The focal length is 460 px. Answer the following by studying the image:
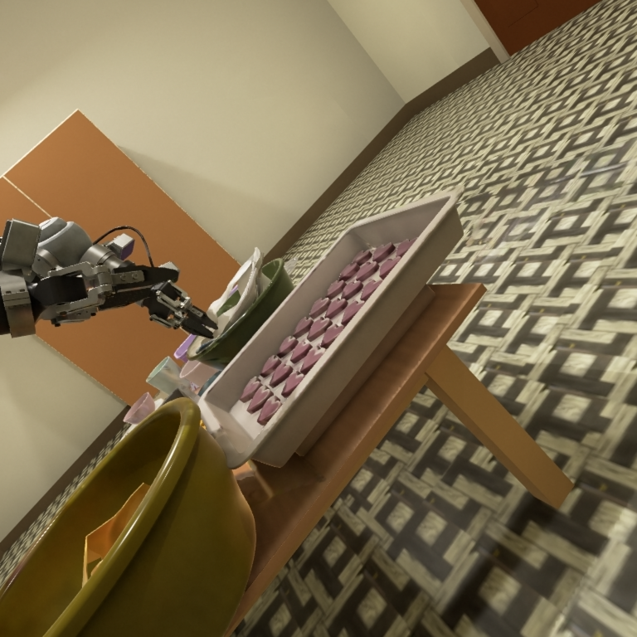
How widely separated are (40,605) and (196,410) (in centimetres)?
30.2

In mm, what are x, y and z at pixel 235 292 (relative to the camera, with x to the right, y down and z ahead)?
(-186, -59, 1031)

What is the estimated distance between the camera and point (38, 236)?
0.416 metres

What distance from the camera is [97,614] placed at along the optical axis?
13.05 inches

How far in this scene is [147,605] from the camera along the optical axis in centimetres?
34.9

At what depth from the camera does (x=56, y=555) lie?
55.5 centimetres

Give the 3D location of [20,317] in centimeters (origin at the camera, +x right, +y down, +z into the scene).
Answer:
(-25.9, -0.1, 39.7)

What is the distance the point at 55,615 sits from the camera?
519mm

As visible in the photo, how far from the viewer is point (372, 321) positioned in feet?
1.725

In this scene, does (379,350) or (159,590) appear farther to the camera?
(379,350)

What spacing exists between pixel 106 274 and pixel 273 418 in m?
0.212

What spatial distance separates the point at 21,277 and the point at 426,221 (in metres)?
0.481

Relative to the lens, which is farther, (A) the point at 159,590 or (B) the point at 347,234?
(B) the point at 347,234

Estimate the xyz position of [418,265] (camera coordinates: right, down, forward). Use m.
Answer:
(0.120, -0.063, 0.548)

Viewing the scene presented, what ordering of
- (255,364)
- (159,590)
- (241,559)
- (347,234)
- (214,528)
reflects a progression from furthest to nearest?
1. (347,234)
2. (255,364)
3. (241,559)
4. (214,528)
5. (159,590)

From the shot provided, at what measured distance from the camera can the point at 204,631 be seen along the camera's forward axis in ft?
1.295

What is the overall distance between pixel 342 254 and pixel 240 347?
244 millimetres

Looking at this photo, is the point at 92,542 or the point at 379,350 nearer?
the point at 92,542

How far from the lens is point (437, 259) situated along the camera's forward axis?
562 millimetres

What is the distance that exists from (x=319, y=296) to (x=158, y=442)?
0.346 meters

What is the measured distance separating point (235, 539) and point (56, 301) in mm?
272

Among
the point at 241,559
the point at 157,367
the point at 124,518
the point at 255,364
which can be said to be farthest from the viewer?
the point at 157,367

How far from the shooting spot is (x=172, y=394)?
108.3cm
